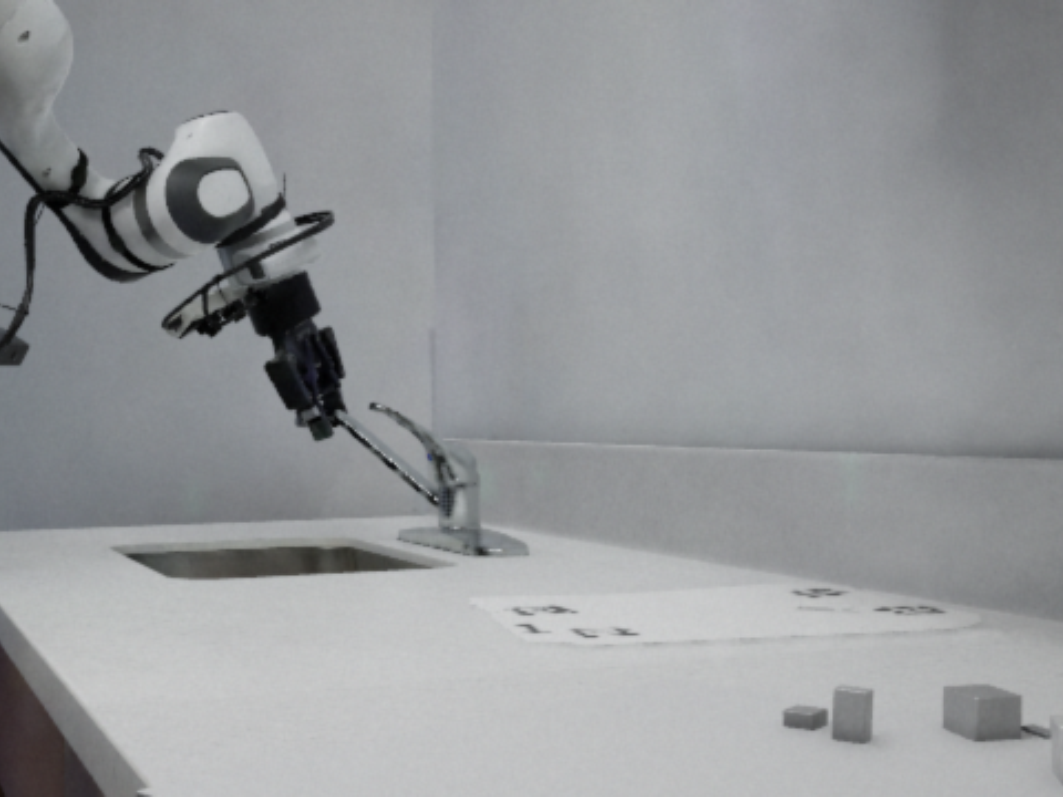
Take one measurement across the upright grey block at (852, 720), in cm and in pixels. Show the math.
True size ≈ 2.1 cm
Edges: (851, 741), (854, 686)
Size in the image = √((854 − 851)² + (741 − 686)²) = 55 px
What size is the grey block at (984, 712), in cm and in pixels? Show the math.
True size ≈ 2.9 cm
Edges: (943, 712), (1020, 712)
Size in the image = 1020 − 943 = 77 px
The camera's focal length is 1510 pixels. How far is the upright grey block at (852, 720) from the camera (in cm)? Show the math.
Depth = focal length × true size ÷ size in the image = 1510 × 2.1 ÷ 55 = 57.7 cm
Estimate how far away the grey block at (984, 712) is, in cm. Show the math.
Depth = focal length × true size ÷ size in the image = 1510 × 2.9 ÷ 77 = 56.9 cm
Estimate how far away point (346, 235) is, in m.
2.067
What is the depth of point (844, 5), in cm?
118.4
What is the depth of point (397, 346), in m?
2.034
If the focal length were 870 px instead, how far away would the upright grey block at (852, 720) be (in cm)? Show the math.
Depth = focal length × true size ÷ size in the image = 870 × 2.1 ÷ 55 = 33.2 cm
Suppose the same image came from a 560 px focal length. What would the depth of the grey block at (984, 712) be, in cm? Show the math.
Depth = focal length × true size ÷ size in the image = 560 × 2.9 ÷ 77 = 21.1 cm
